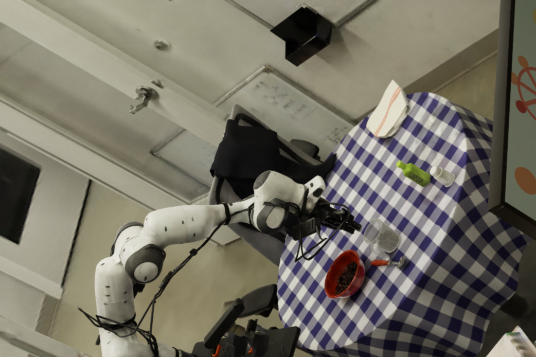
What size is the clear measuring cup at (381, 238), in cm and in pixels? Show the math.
Actual size ≈ 10.9 cm
Edge pixels: (366, 229), (396, 248)
Size in the image = √((396 - 366)² + (248 - 229)²) = 36 px
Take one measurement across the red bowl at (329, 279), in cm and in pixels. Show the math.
Actual size ≈ 15.5 cm
Edge pixels: (334, 298), (357, 253)
Size in the image = √((357 - 334)² + (298 - 253)²) = 51 px
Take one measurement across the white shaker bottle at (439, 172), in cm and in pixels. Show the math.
Actual size ≈ 7.9 cm
Edge pixels: (432, 167), (453, 183)
Size in the image = √((453 - 432)² + (183 - 167)²) = 26 px
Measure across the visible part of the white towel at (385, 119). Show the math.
Actual size ≈ 17.7 cm
Edge pixels: (376, 136), (403, 90)
Size in the image = √((403 - 376)² + (136 - 90)²) = 53 px
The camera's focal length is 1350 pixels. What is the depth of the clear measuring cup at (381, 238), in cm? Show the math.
Depth = focal length · actual size / size in the image = 1350 · 10.9 / 36 = 408.8 cm
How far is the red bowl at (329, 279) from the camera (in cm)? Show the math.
Depth = focal length · actual size / size in the image = 1350 · 15.5 / 51 = 410.3 cm
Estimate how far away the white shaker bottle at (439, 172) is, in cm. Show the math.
Depth = focal length · actual size / size in the image = 1350 · 7.9 / 26 = 410.2 cm
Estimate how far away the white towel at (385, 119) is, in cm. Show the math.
Depth = focal length · actual size / size in the image = 1350 · 17.7 / 53 = 450.8 cm
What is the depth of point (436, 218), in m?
4.003
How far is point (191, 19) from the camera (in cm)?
563.9
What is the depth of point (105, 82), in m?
5.649
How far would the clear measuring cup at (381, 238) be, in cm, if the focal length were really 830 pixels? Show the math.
Depth = focal length · actual size / size in the image = 830 · 10.9 / 36 = 251.3 cm
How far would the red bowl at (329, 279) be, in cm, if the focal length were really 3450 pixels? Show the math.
Depth = focal length · actual size / size in the image = 3450 · 15.5 / 51 = 1048.5 cm
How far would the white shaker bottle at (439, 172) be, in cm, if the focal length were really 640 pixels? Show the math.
Depth = focal length · actual size / size in the image = 640 · 7.9 / 26 = 194.5 cm
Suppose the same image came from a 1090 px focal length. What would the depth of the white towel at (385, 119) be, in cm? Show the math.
Depth = focal length · actual size / size in the image = 1090 · 17.7 / 53 = 364.0 cm
